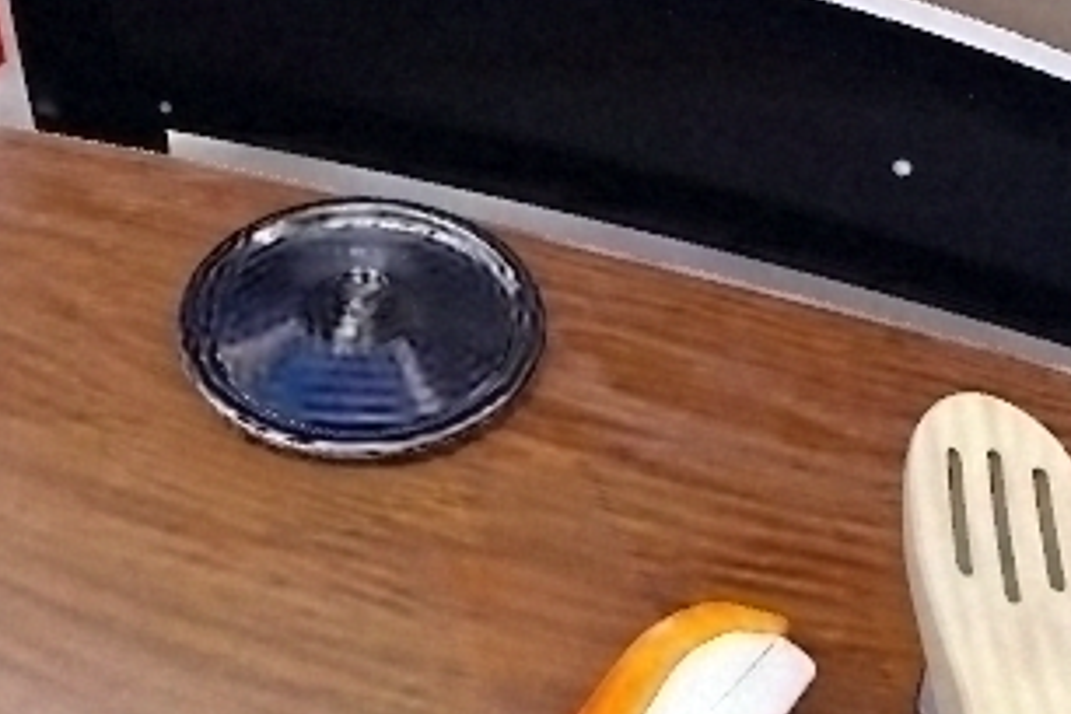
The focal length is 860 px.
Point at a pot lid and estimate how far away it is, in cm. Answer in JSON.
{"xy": [299, 358], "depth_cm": 21.1}
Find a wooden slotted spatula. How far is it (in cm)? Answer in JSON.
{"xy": [999, 656], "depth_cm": 8.2}
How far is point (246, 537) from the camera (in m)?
0.176
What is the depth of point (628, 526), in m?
0.189
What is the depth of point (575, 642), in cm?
16.7
